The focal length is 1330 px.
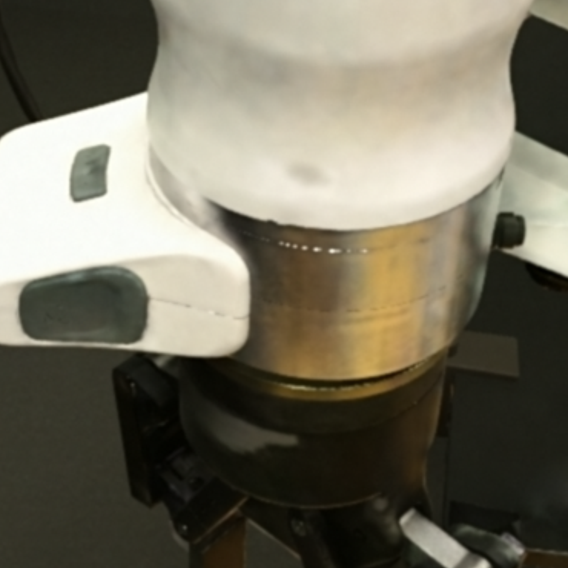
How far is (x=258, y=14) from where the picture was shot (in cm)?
25.9

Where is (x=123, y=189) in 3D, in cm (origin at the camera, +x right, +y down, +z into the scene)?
(-3.8, -2.3, 32.0)

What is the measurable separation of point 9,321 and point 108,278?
0.028 metres

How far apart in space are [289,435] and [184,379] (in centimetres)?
3.6

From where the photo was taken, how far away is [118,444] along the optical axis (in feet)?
6.444

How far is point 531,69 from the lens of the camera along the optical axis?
47.77 inches

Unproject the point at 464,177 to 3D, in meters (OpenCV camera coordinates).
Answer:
(0.040, -0.024, 0.294)

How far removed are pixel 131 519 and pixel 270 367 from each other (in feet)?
5.215

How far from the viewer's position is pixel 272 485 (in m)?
0.355

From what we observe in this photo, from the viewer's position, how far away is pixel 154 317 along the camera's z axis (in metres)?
0.315

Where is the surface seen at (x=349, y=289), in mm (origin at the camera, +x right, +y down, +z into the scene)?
(15, 1, 300)

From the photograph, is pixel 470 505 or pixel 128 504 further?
pixel 128 504

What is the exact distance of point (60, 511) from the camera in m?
1.872

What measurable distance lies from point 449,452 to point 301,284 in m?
0.592

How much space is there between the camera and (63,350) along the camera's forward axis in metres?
2.107

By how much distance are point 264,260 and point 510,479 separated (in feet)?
1.939

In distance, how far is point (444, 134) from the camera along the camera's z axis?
28.5cm

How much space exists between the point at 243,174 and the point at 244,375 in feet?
0.207

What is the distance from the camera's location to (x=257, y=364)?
0.318 m
